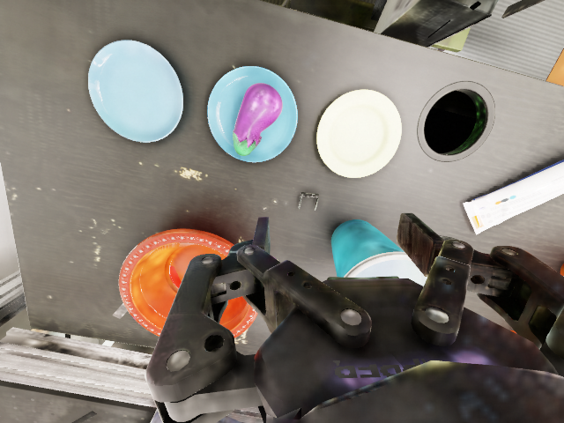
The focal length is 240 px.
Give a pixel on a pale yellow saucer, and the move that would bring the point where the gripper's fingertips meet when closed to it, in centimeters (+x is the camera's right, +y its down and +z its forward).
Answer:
(352, 125), offset (4.7, -10.5, 10.9)

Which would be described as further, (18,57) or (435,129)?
(435,129)

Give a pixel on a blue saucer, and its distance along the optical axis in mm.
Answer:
[119, 85], 264 mm

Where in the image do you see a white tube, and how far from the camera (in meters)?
[519,194], 0.292 meters

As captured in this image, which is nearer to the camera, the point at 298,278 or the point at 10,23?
the point at 298,278

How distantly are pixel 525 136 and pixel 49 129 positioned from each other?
21.96 inches

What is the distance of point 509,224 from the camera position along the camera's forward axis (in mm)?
329

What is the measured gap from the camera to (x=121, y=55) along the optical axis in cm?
25.2

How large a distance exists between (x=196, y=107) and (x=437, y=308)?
11.35 inches

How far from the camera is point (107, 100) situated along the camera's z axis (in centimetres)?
26.8

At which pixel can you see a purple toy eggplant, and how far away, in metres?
[248,120], 0.245 metres

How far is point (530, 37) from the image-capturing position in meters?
0.89

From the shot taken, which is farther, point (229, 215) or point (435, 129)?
point (435, 129)

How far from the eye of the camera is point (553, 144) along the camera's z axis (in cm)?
29.2

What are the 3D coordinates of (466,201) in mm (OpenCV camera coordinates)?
(240, -13, 317)

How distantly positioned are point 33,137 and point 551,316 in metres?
0.46

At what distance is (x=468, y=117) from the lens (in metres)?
0.48

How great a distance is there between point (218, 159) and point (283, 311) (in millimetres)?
235

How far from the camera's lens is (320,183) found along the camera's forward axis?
308 mm

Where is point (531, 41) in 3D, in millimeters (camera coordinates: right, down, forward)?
(912, -619, 890)

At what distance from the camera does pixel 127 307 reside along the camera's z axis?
1.025 ft
